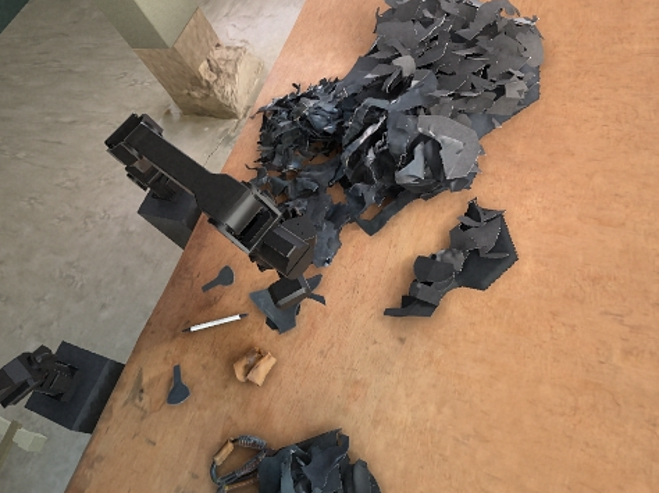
Q: What's the length of the vector from the shears at column 228, row 445 to the spot at pixel column 364, row 13?
A: 1066 millimetres
Q: Give an estimate of the distance between the spot at pixel column 256, row 314 and the spot at pixel column 385, row 392.
A: 288 millimetres
Q: Between the spot at pixel column 364, row 13 and the spot at pixel column 494, row 15, which is nearer the lens?
A: the spot at pixel column 494, row 15
Q: How do the shears at column 228, row 445 and the spot at pixel column 314, row 193 compare, which is closer to the camera?
A: the shears at column 228, row 445
Q: Quick sanity check: the spot at pixel column 440, row 39 more than 480 millimetres out from the camera?
A: yep
Q: How far into the scene is the spot at pixel column 385, row 392, counting from the camera?
A: 799 millimetres
Q: Could you estimate how far the spot at pixel column 256, row 314 is from the camera?
A: 936 millimetres
Q: Estimate depth: the spot at pixel column 338, row 172.
A: 1019 millimetres
